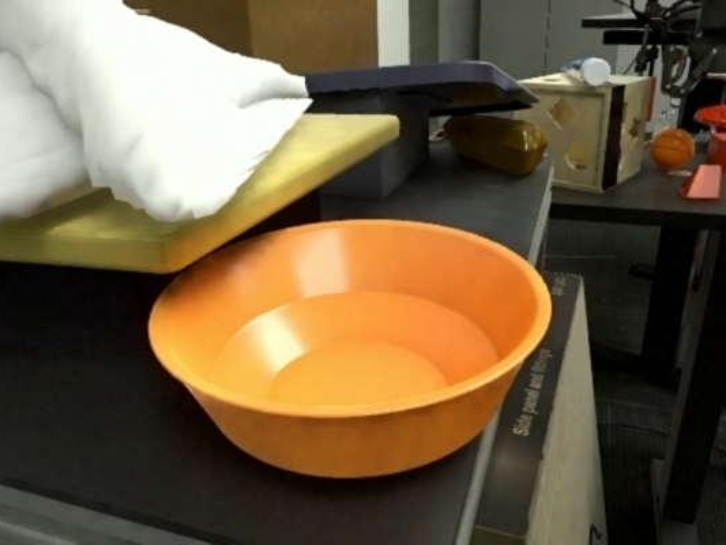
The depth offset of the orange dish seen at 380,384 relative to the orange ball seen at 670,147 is -58.6 cm.
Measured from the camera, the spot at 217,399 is 19.9 cm away.
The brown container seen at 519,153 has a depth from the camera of 59.1 cm.
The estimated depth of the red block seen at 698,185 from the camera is 76.5 cm.
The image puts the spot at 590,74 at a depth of 75.5 cm.
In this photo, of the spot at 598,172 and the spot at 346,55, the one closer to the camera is the spot at 598,172.
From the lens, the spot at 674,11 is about 82.8 cm away.
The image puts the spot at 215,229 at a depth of 27.4 cm.
